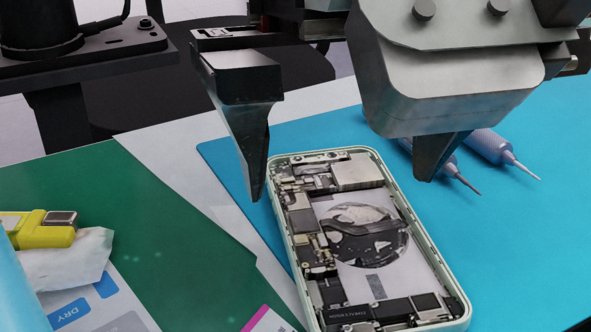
the white tissue at (81, 267) distance to camera: 28.6 centimetres
estimated 3D distance, the purple-grey screwdriver at (496, 152) to the surface at (26, 307): 27.6 centimetres
range to the surface at (391, 228): 31.1 centimetres
sensor-to-surface at (186, 97) distance: 101.6 centimetres
